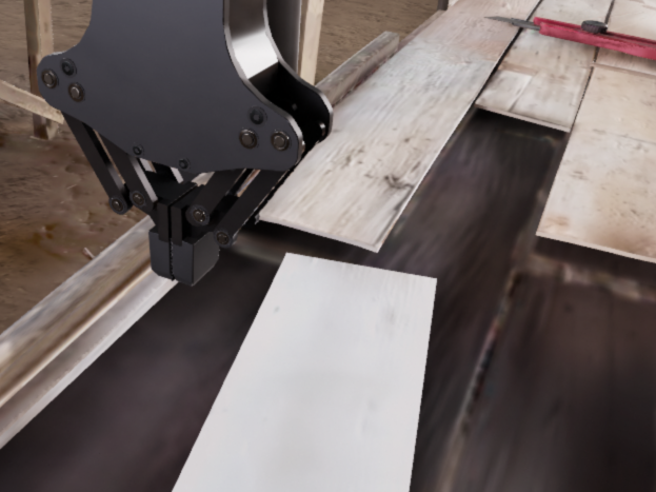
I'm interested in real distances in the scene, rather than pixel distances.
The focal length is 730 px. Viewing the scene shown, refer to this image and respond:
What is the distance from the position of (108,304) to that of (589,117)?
378 millimetres

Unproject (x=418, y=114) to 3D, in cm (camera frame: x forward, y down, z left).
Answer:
(49.5, -8.9, -6.1)

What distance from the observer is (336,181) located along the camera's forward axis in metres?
0.41

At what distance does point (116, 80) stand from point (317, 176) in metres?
0.20

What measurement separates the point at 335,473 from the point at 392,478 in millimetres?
19

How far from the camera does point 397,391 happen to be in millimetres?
276

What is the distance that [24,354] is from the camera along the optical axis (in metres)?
0.26

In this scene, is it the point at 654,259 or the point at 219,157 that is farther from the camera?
the point at 654,259

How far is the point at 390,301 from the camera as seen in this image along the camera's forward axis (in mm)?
326

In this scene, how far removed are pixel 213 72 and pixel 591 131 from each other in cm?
37.1

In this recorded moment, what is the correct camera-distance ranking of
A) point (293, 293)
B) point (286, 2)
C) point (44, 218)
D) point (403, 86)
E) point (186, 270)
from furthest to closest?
point (44, 218)
point (286, 2)
point (403, 86)
point (293, 293)
point (186, 270)

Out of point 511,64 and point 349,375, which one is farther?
point 511,64

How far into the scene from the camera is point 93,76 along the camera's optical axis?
219mm

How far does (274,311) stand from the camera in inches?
12.32

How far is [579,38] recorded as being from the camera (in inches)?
26.87

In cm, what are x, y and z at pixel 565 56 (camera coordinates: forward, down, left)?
(65.1, -16.8, -21.1)

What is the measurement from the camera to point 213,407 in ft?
0.86
